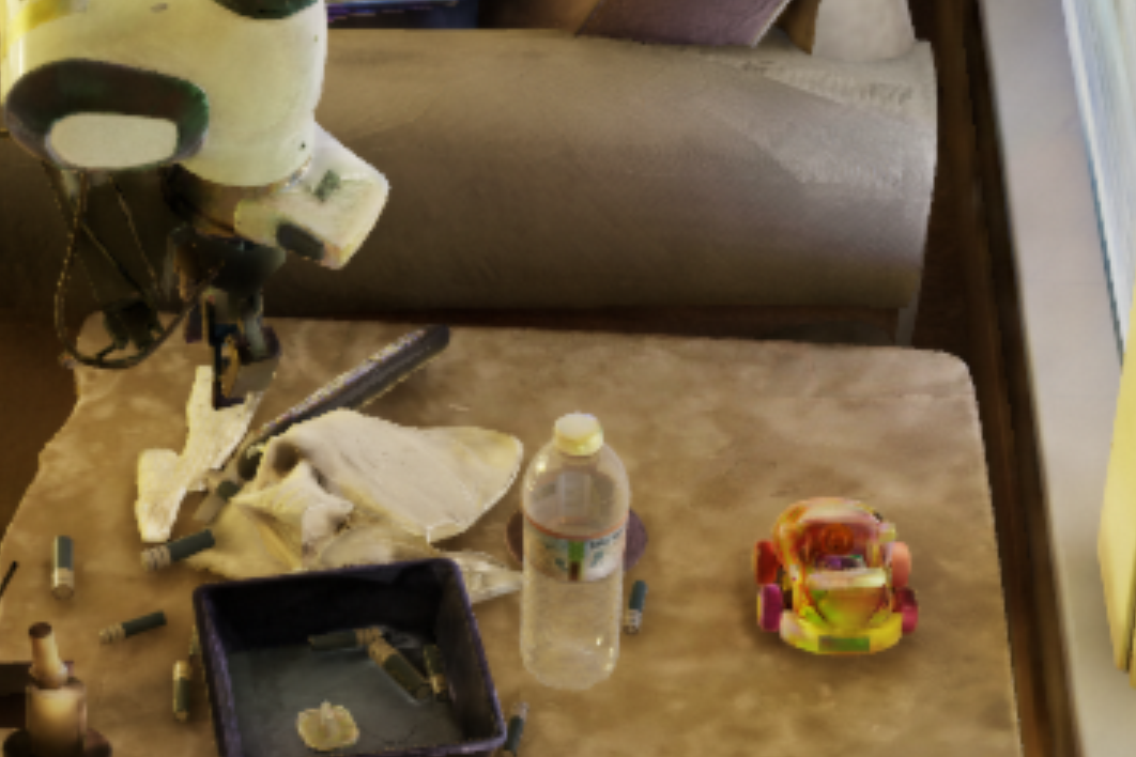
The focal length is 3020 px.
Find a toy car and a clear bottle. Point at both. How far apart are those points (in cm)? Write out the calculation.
Toy car: at (848, 614), depth ~ 188.9 cm
Clear bottle: at (585, 566), depth ~ 183.1 cm
Difference in the image plane ~ 17.4 cm
Depth difference = 188.9 - 183.1 = 5.8 cm
Straight-line distance = sqrt(difference in the image plane**2 + depth difference**2) = sqrt(17.4**2 + 5.8**2) = 18.3 cm
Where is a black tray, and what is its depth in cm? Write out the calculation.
Location: (261, 639)
Opposite edges: (205, 696), (487, 665)
Span in pixels = sqrt((487 - 205)**2 + (696 - 665)**2) = 284 px
True span ~ 17.3 cm
Depth = focal length * true span / span in pixels = 3020 * 17.3 / 284 = 184.0 cm
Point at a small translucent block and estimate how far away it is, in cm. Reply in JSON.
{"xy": [332, 723], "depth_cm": 184.7}
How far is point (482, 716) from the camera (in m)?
1.820
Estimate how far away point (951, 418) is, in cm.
211.9
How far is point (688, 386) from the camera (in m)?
2.154
